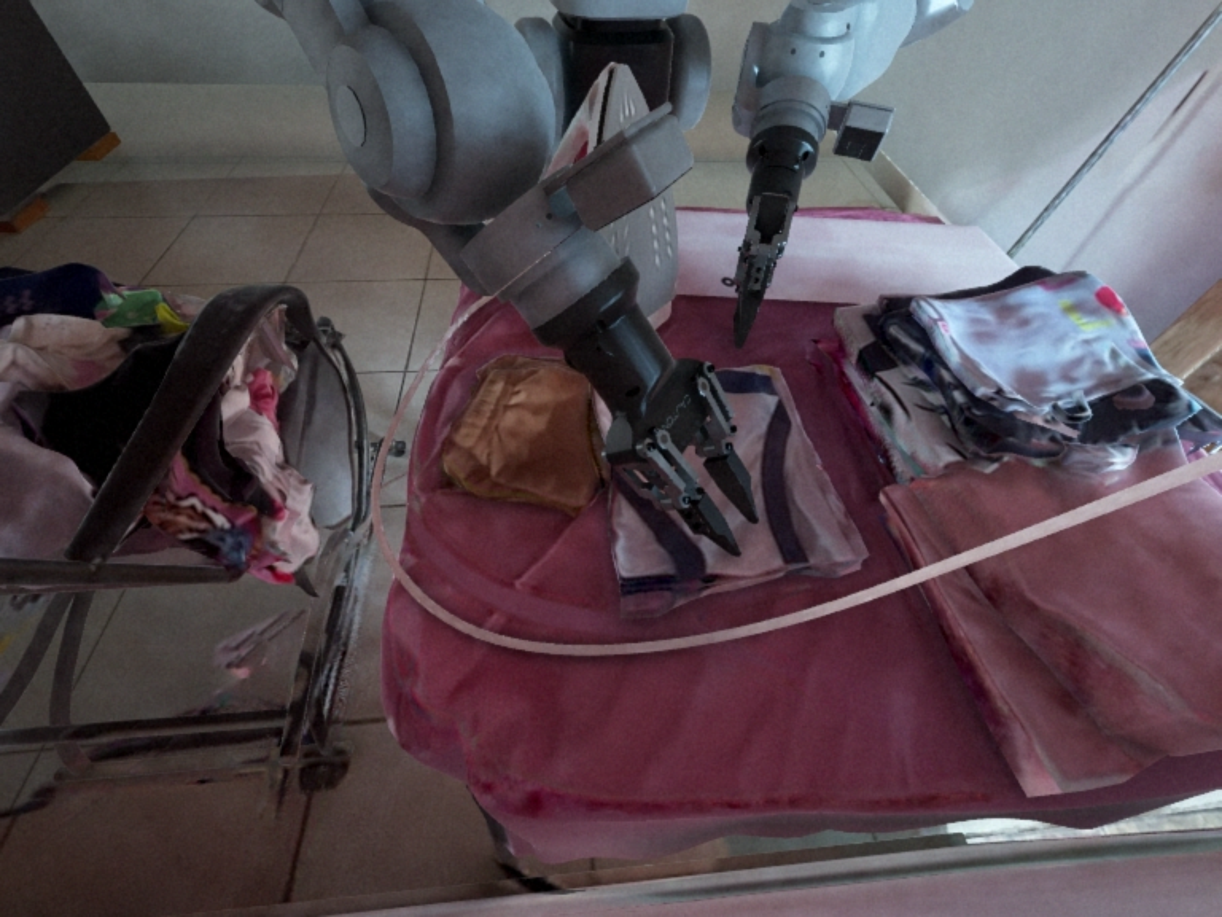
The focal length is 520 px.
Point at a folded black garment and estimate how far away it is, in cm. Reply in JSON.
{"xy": [1176, 406], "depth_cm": 37.3}
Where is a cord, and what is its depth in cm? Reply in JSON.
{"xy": [1187, 472], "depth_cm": 19.0}
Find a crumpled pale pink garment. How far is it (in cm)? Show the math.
Pixel: (258, 435)
Edge pixels: (233, 386), (314, 558)
Apparent span = √((314 - 233)² + (558 - 386)²) = 190 px
Physical span ≈ 24.9 cm
Distance = focal length · physical span / apparent span = 520 · 24.9 / 190 = 68.1 cm
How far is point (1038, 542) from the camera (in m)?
0.321
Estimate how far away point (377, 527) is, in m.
0.380
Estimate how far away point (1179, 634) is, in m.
0.271
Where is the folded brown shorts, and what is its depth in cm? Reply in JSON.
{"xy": [532, 414], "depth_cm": 44.3}
